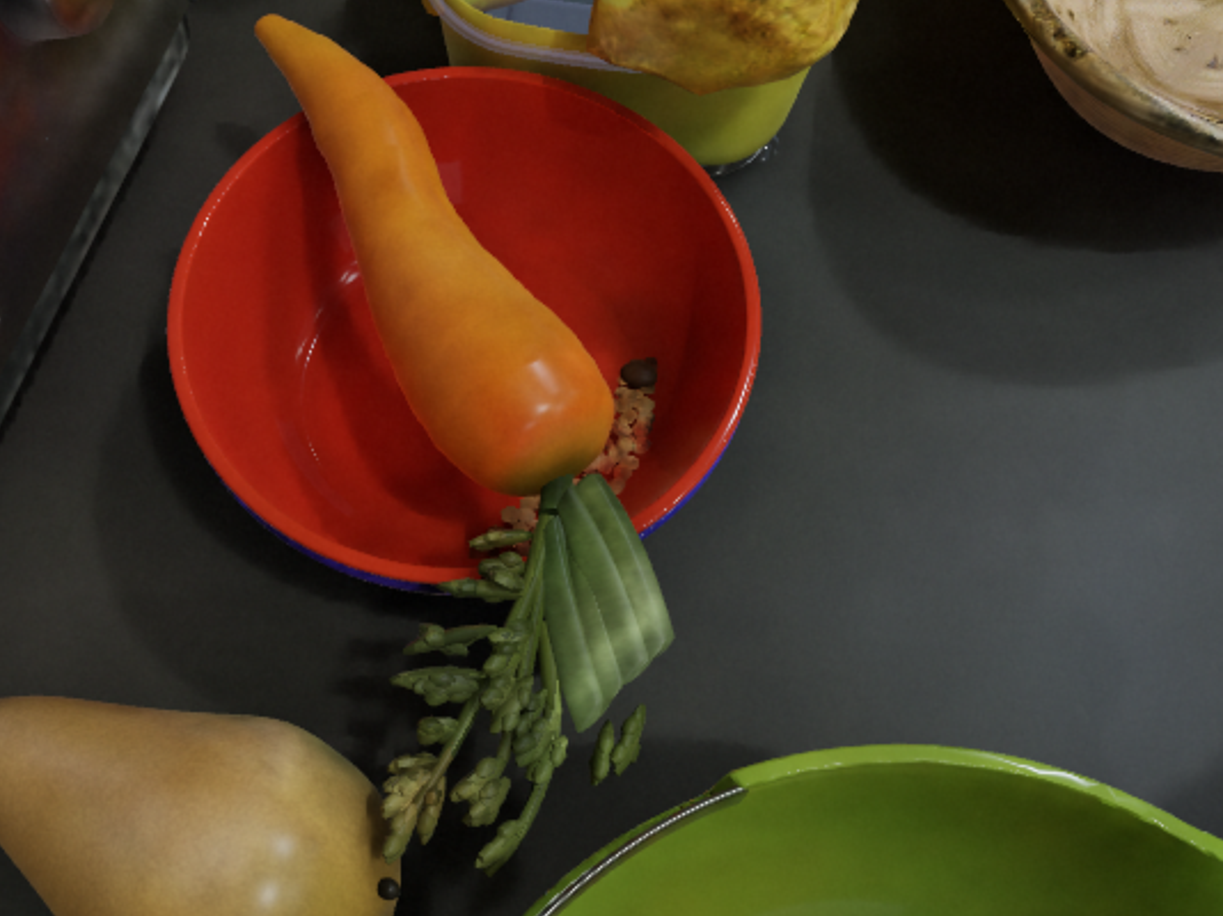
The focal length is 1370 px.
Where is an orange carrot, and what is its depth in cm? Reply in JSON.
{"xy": [543, 381], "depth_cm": 28.7}
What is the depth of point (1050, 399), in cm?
37.5
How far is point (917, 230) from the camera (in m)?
0.396
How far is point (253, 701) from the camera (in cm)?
34.1
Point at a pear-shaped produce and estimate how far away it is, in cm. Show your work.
Position in the image: (108, 825)
Endpoints: (50, 911), (298, 725)
Apparent size = √((298 - 50)² + (911 - 725)²) = 310 px
Physical size ≈ 6.1 cm
Depth = focal length × physical size / apparent size = 1370 × 6.1 / 310 = 27.0 cm
